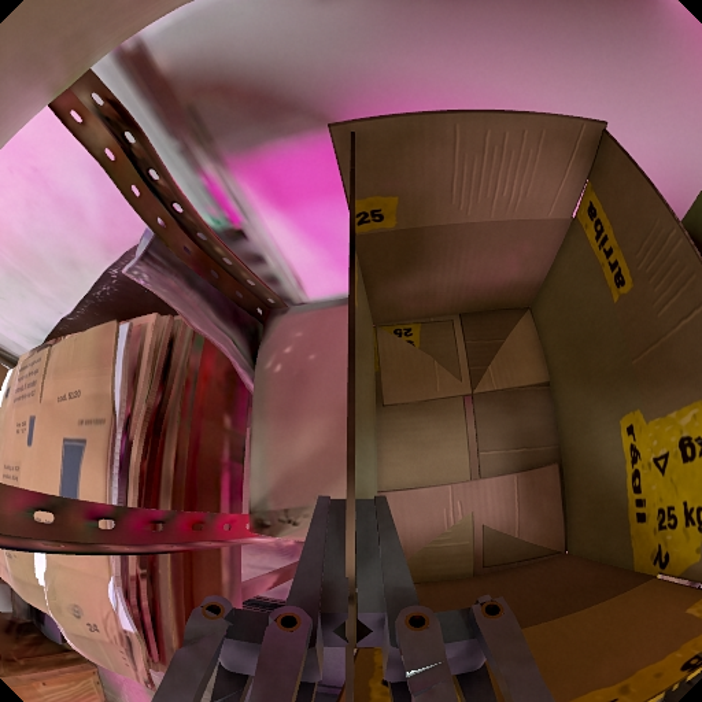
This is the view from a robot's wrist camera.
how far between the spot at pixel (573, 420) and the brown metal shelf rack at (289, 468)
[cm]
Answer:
31.6
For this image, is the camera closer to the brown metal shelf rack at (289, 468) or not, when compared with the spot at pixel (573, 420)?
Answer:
No.
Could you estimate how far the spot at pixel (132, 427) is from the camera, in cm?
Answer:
33.7
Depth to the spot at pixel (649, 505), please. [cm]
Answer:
14.4
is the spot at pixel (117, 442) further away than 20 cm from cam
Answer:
Yes.
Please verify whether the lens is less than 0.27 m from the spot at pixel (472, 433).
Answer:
No.
